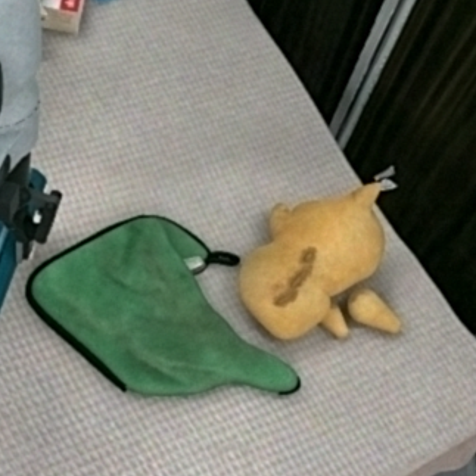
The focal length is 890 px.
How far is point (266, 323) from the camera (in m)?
1.013
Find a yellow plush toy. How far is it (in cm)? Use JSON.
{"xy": [302, 249], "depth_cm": 101.2}
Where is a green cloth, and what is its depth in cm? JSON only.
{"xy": [133, 305], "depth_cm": 100.0}
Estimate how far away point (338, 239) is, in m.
1.019
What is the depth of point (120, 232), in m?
1.039
